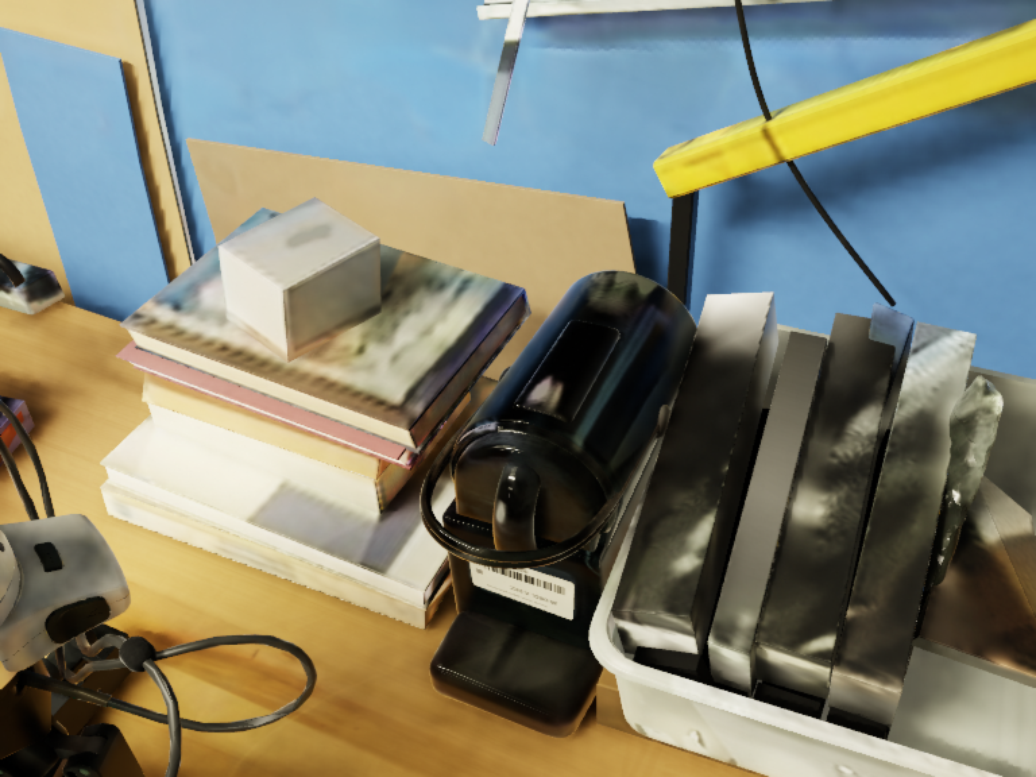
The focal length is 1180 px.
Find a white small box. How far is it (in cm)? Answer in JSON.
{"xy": [286, 292], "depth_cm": 78.3}
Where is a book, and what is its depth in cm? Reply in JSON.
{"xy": [463, 327], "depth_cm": 85.0}
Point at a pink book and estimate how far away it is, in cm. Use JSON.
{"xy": [134, 358], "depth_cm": 85.6}
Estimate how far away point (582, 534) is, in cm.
67.8
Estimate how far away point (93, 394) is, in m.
1.04
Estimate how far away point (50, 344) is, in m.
1.09
